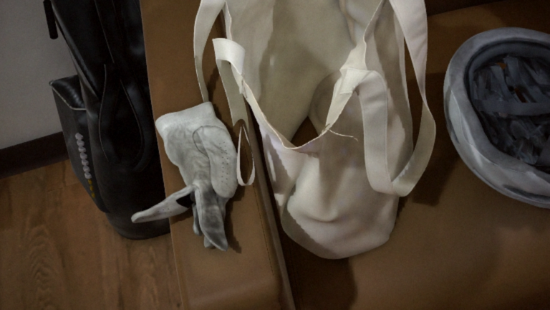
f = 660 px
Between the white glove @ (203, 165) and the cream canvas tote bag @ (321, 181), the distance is 13.0 cm.
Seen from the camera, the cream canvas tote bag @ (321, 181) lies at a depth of 72.8 cm.
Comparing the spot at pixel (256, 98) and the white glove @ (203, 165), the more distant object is the spot at pixel (256, 98).
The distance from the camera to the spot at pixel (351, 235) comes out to 85.3 cm.
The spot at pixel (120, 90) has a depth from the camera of 109.3 cm.
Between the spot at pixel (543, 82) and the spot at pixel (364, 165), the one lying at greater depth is the spot at pixel (543, 82).
